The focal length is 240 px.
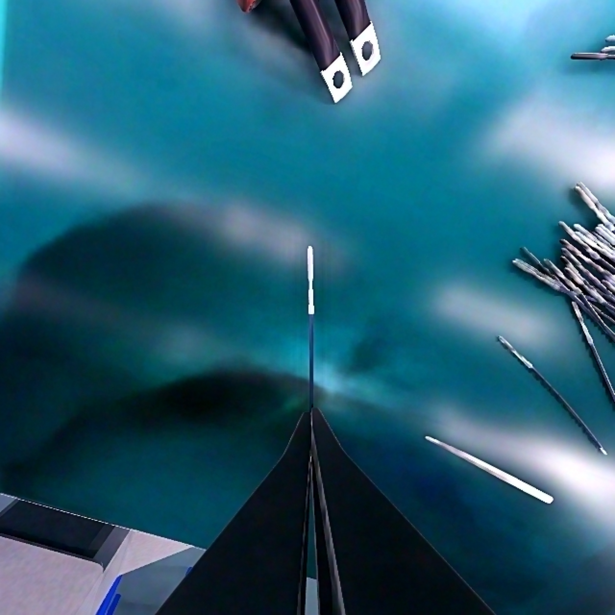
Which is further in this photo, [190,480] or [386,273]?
[190,480]

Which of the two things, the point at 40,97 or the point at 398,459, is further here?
the point at 398,459

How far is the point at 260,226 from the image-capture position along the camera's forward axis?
0.337ft

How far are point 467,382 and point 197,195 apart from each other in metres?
0.152

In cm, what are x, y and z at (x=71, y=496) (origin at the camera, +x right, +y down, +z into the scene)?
(-13.2, 10.5, 13.5)

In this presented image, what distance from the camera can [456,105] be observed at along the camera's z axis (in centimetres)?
9.3

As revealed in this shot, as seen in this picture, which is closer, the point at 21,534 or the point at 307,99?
the point at 307,99

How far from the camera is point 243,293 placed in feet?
0.358

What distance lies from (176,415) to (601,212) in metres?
0.210

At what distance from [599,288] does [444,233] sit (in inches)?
3.03

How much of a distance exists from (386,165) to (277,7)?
66 millimetres

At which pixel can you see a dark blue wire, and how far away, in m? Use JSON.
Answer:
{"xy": [309, 307], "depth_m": 0.086}

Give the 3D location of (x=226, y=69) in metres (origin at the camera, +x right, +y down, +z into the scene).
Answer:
(-0.030, -0.089, 0.090)

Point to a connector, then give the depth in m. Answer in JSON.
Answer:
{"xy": [332, 55], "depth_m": 0.082}

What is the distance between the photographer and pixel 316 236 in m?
0.104

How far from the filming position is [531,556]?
0.480 ft

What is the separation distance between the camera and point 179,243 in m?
0.104

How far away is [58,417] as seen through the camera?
0.123m

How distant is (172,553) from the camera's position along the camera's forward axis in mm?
566
